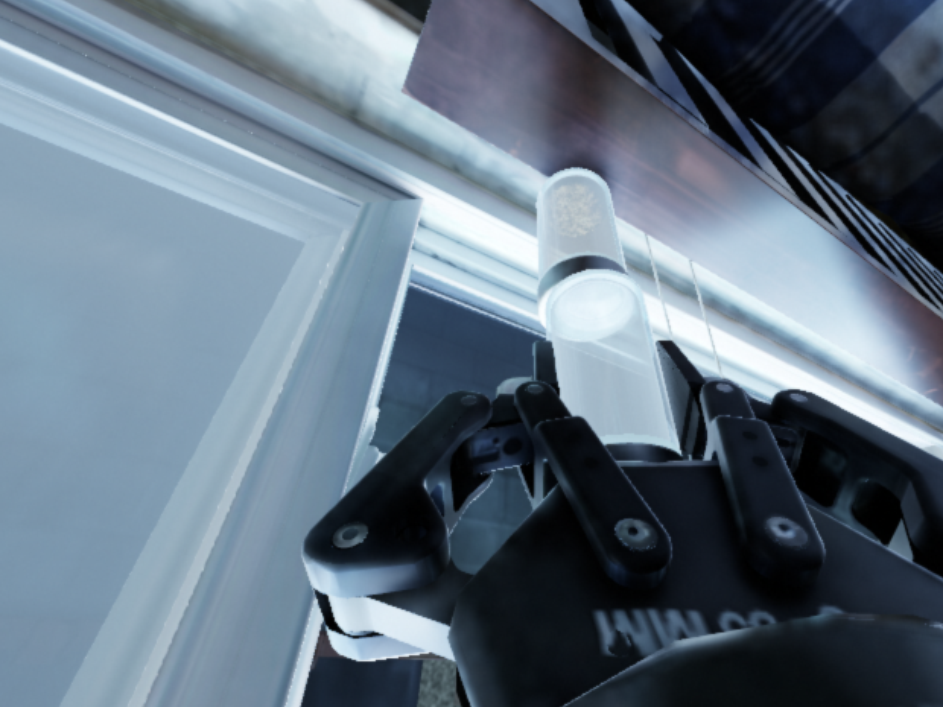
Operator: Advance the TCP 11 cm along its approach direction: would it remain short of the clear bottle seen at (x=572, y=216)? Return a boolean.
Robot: false
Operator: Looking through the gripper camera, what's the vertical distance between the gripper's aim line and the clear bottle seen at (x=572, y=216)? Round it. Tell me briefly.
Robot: About 5 cm up.
